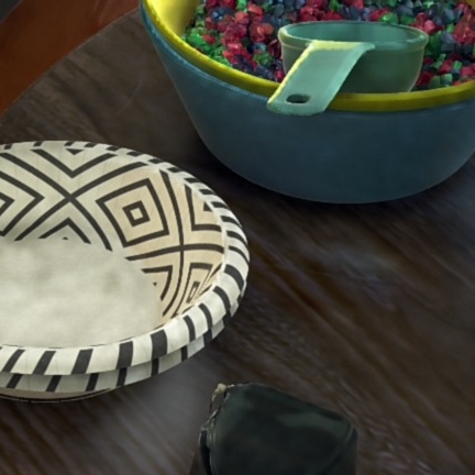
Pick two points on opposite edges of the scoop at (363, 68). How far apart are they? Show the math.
Physical size ~ 5.7 cm
Endpoints: (283, 68), (421, 68)
Apparent size = 421 - 283 = 138 px
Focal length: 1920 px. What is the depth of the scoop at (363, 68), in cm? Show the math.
Depth = focal length * physical size / apparent size = 1920 * 5.7 / 138 = 79.3 cm
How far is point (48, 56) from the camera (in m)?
1.419
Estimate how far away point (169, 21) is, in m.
0.830
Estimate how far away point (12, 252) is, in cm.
77.1
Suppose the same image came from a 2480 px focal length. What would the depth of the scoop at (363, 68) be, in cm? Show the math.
Depth = focal length * physical size / apparent size = 2480 * 5.7 / 138 = 102.4 cm
